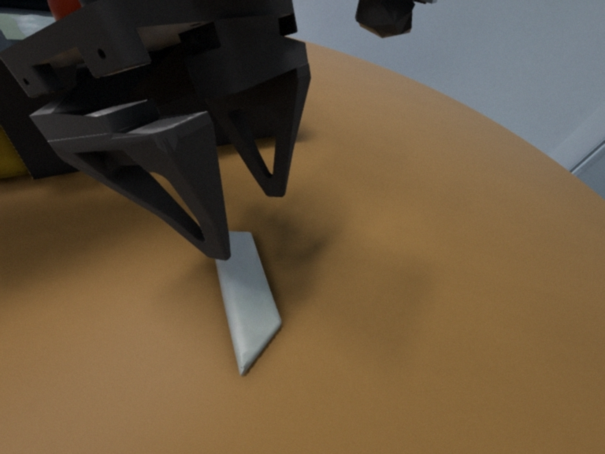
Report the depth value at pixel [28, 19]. Measured from the camera, pixel [28, 19] is 23.5 cm away.
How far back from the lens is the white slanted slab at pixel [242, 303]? Relative to the camera, the white slanted slab at pixel [242, 303] sits at a depth of 16.3 cm.
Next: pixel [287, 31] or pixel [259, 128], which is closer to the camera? Between pixel [259, 128] and pixel [287, 31], the nearer to the camera turns out to be pixel [287, 31].
